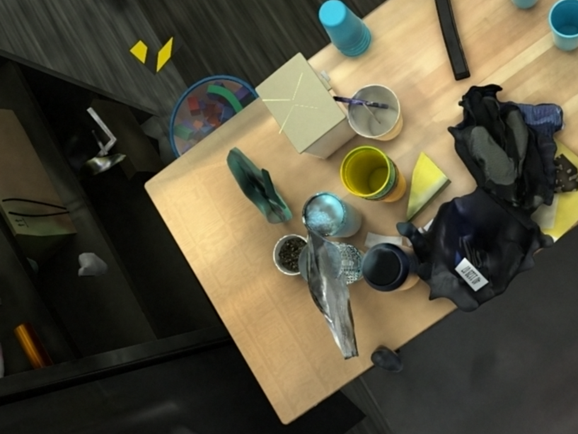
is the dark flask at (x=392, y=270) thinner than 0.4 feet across yes
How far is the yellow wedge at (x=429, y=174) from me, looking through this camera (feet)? 4.6 feet
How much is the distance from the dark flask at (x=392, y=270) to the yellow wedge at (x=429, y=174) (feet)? 0.8 feet
